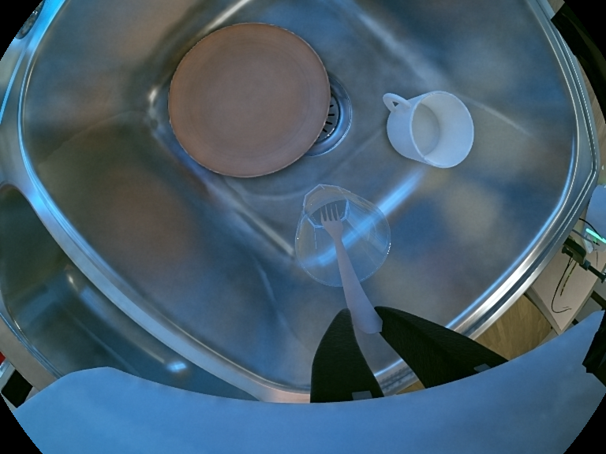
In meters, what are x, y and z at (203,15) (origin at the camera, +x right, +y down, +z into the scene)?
(-0.117, -0.250, 0.184)

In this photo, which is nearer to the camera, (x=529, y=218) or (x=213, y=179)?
(x=529, y=218)

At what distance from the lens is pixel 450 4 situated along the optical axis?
11.9 centimetres

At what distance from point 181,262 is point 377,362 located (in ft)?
0.630

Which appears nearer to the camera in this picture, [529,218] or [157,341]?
[529,218]

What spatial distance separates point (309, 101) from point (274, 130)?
2.25 inches

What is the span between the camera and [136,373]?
336 millimetres

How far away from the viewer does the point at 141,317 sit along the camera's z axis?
0.135 m

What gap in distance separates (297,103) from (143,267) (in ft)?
0.801

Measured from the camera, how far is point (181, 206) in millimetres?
231

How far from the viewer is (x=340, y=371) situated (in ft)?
0.208

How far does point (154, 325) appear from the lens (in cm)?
13.8

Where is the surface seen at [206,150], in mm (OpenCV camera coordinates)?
(-118, -93, 265)

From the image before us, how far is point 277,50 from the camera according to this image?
0.233 meters

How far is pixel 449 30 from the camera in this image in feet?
0.494

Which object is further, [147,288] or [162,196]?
[162,196]

